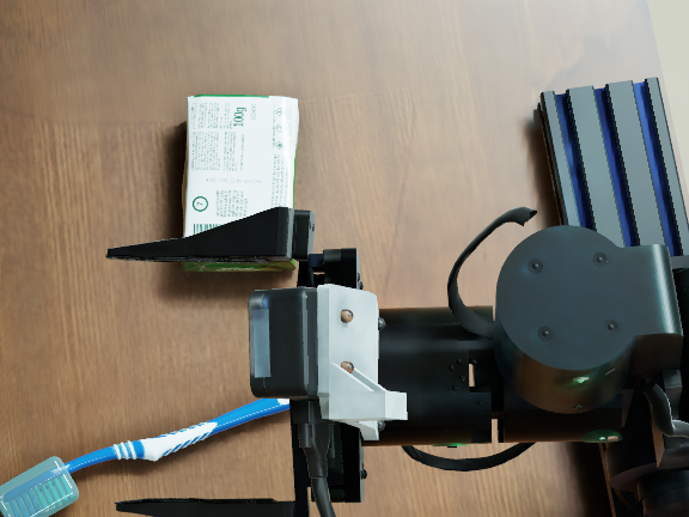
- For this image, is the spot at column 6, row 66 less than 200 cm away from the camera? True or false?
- true
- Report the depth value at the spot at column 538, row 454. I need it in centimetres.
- ~123 cm
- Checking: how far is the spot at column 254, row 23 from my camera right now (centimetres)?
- ~130 cm
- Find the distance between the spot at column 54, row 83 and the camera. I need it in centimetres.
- ~129 cm
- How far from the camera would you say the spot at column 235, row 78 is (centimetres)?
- ~129 cm
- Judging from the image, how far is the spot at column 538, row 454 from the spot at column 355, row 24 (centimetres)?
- ~24 cm
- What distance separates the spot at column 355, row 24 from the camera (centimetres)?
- ~131 cm
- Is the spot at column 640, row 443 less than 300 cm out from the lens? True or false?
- true
